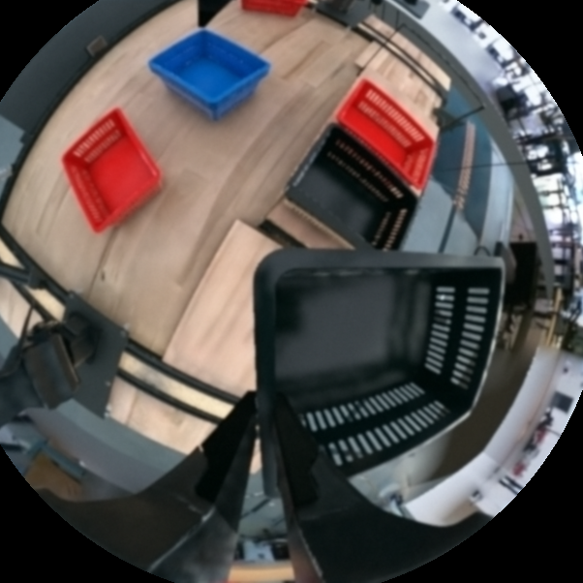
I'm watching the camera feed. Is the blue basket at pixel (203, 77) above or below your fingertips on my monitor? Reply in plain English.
In the frame, the blue basket at pixel (203, 77) is above the fingertips.
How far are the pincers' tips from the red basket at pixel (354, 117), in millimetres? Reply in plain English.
approx 387 millimeters
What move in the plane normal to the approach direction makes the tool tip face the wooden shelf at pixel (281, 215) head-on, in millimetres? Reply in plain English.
Move 9 millimeters right and 76 millimeters up.
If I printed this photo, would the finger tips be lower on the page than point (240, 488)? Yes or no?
No.
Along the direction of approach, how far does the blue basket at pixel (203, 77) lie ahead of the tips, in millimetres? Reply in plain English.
The blue basket at pixel (203, 77) is 258 millimeters ahead.
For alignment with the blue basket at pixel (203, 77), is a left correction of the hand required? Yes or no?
Yes.
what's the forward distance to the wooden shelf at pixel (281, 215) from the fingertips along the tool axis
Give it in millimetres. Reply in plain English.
Close to 224 millimeters.
